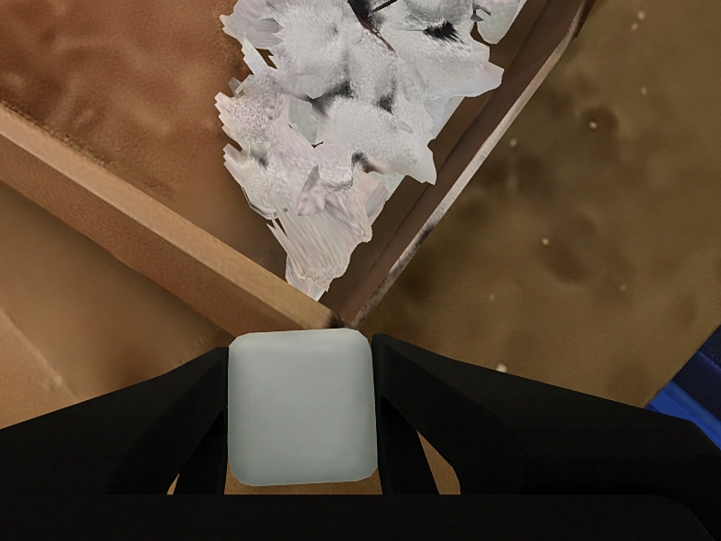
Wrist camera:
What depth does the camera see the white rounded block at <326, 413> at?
Maybe 12.5 cm.
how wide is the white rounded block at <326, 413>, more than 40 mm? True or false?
false
